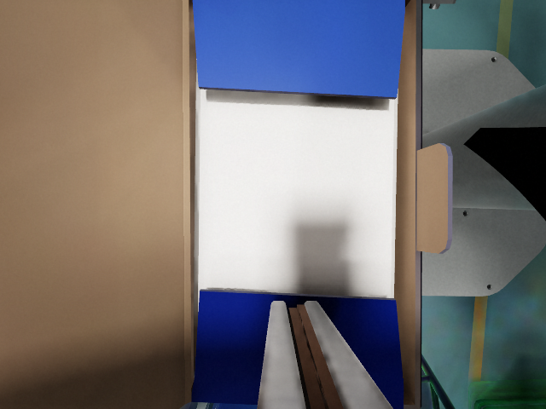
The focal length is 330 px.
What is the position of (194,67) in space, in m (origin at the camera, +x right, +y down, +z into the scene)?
(-0.026, -0.045, 0.108)

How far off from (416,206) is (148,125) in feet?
0.260

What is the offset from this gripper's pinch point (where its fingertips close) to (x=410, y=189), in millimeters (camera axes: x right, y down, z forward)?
(36, -45, 11)

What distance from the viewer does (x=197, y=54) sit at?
0.094 m

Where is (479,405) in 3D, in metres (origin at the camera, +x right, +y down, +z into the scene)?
(0.701, 0.682, 1.137)

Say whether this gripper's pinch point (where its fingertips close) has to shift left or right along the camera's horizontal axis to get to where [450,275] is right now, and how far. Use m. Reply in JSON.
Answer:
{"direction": "right", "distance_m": 0.408}

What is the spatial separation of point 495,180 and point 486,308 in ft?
3.126

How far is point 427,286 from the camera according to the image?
0.781 m

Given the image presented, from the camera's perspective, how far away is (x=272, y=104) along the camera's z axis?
0.339 feet

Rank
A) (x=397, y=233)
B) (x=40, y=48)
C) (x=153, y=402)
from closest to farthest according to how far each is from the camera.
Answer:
(x=40, y=48) < (x=153, y=402) < (x=397, y=233)

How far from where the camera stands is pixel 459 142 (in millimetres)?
492

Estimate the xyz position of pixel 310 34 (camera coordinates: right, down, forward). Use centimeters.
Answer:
(1.1, -4.9, 9.6)

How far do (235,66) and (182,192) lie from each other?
0.039 meters

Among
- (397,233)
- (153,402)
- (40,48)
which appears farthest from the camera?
(397,233)

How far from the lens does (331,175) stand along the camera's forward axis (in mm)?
104

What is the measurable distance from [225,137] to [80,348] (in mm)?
67

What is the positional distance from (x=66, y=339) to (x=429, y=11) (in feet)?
4.610

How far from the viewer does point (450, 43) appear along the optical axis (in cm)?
114.9

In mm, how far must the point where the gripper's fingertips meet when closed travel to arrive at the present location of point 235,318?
19

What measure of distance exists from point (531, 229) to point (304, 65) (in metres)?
0.920

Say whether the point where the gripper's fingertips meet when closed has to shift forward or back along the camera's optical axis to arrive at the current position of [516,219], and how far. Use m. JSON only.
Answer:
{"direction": "forward", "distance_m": 0.695}

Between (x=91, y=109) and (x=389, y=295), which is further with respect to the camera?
(x=389, y=295)

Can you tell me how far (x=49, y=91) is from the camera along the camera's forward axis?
6.4 centimetres

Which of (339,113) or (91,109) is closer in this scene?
(91,109)

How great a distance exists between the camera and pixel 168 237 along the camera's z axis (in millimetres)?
90

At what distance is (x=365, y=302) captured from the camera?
9.6 centimetres

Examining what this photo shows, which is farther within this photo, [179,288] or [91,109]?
[179,288]
